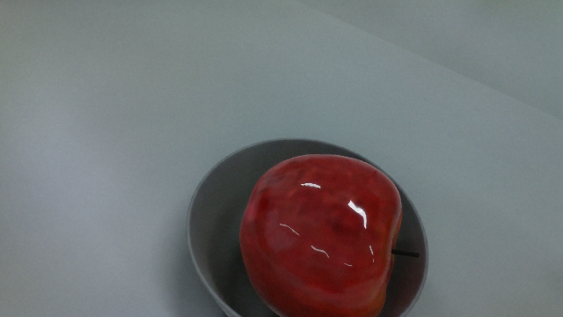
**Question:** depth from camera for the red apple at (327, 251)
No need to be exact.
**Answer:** Close to 13 cm.

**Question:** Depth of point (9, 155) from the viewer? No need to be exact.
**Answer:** About 23 cm from the camera.

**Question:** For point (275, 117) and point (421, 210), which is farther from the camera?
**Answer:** That's point (275, 117).

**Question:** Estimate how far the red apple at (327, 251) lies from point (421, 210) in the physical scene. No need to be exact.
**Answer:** Around 15 cm, point to point.

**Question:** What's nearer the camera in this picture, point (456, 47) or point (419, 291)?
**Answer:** Point (419, 291), by the look of it.

